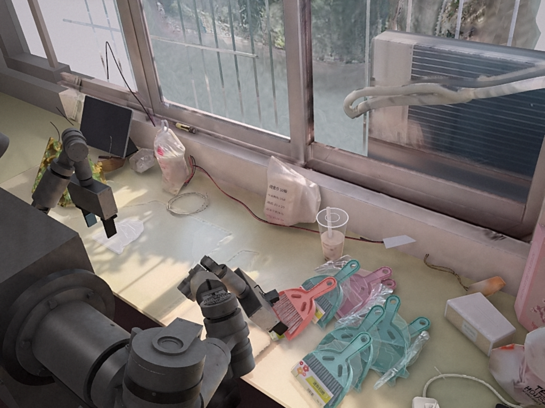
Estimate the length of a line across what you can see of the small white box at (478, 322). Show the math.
True span ≈ 10.0 cm
Edge pixels: (465, 335), (494, 307)
Span in pixels = √((494 − 465)² + (335 − 307)²) = 40 px
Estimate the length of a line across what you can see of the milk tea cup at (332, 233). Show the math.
True span ≈ 7.2 cm
Edge pixels: (320, 236), (345, 231)
Span in pixels = √((345 − 320)² + (236 − 231)²) = 25 px
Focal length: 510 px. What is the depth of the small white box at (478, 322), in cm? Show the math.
Depth = focal length × true span / span in pixels = 510 × 10.0 / 40 = 127.5 cm
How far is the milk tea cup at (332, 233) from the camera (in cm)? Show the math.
Depth = focal length × true span / span in pixels = 510 × 7.2 / 25 = 146.9 cm
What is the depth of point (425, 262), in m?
1.437
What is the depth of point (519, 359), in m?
1.094
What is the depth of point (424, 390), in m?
1.125
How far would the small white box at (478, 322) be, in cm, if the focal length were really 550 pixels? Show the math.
Depth = focal length × true span / span in pixels = 550 × 10.0 / 40 = 137.5 cm
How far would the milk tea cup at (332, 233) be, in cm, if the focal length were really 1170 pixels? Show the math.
Depth = focal length × true span / span in pixels = 1170 × 7.2 / 25 = 337.0 cm
